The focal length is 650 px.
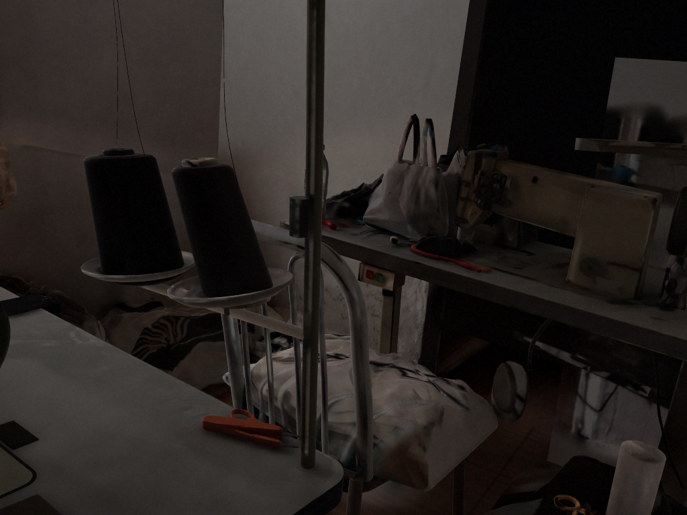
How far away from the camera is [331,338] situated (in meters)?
1.689

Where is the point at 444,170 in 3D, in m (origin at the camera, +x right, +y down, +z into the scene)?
(0.285, -0.245, 1.840)

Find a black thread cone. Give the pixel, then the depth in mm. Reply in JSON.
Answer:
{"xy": [225, 218], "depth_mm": 645}

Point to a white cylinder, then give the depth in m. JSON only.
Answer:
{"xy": [641, 456], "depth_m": 1.069}

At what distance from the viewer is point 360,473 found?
4.181 ft

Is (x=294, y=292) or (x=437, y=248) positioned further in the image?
(x=437, y=248)

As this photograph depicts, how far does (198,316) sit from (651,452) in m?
1.934

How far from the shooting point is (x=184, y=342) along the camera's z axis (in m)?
2.431

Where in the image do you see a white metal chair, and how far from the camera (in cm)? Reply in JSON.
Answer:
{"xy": [365, 430], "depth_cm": 121.6}

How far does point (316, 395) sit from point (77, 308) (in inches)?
81.11

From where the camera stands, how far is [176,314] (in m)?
2.650

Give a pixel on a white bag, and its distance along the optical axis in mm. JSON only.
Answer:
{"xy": [394, 204], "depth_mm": 1717}

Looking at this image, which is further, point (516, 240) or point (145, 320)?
point (145, 320)

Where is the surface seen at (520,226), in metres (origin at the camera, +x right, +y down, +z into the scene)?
(0.474, -0.083, 1.744)

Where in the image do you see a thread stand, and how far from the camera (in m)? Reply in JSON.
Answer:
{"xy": [192, 296], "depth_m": 0.680}

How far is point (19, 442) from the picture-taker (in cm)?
69.5

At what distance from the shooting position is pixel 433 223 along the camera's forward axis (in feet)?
5.527

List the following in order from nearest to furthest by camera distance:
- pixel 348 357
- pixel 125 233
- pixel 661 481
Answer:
pixel 125 233, pixel 661 481, pixel 348 357

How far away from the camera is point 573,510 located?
115.4 centimetres

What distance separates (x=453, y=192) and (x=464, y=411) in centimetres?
62.7

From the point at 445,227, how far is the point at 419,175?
6.12 inches

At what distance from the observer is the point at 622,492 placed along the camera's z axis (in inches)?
42.61
